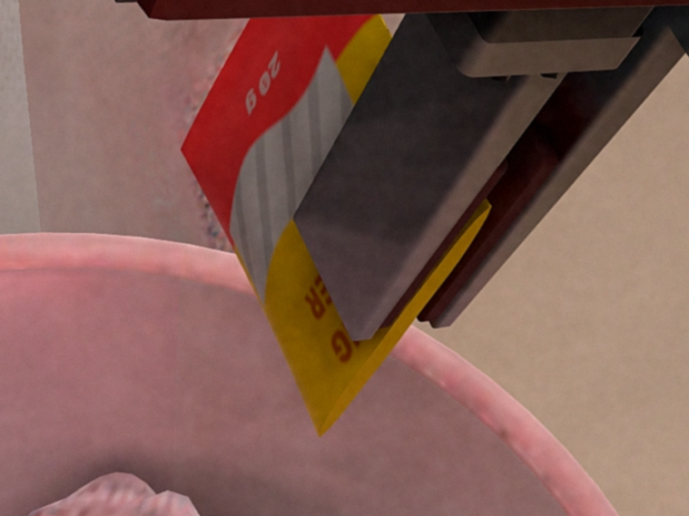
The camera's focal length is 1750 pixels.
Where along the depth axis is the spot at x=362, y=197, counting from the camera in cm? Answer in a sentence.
The spot at x=362, y=197 sits 26 cm from the camera.

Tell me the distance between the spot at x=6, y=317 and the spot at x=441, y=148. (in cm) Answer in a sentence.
The distance of the spot at x=6, y=317 from the spot at x=441, y=148 is about 21 cm.

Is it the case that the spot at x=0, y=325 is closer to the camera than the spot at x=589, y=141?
no

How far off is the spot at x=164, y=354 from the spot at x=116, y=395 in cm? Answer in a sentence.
distance from the spot at x=116, y=395 to the spot at x=164, y=354 is roughly 2 cm

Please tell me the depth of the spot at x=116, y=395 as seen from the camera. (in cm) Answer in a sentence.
Relative to the camera, the spot at x=116, y=395 sits at a depth of 45 cm.

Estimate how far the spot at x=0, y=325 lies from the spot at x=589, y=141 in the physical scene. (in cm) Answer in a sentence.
The 3D distance between the spot at x=589, y=141 and the spot at x=0, y=325 comes to 22 cm.

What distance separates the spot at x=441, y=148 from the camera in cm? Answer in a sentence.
In camera coordinates, the spot at x=441, y=148 has a depth of 24 cm.

